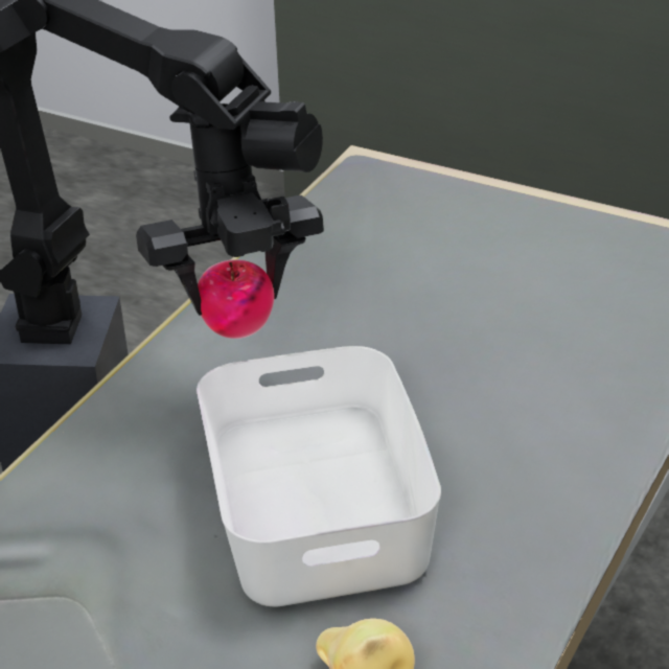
[INFO] sensor-to-red apple seen at (251,294) distance: 1.45 meters
[INFO] range to the white bin seen at (367,490): 1.46 meters
[INFO] camera range to the spot at (133,594): 1.36 meters
[INFO] camera depth of the spot at (295,395): 1.54 meters
[INFO] distance from the spot at (138,494) to the white bin seen at (367,490): 0.24 meters
[INFO] straight-line distance the spot at (71,246) to the red apple seen at (251,294): 0.27 meters
[INFO] the spot at (138,494) camera range: 1.47 meters
